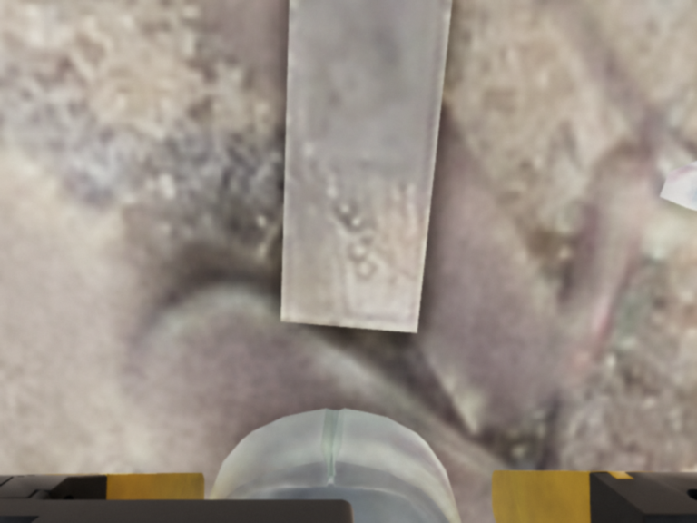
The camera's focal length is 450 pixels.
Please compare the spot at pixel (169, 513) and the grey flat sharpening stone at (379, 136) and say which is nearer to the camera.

spot at pixel (169, 513)

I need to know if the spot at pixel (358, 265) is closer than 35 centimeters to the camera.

yes

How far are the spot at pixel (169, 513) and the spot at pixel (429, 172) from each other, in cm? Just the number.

11.3

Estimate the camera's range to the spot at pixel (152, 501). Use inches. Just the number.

2.9

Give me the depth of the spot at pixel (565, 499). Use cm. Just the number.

10.4

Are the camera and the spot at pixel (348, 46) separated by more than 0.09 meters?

yes

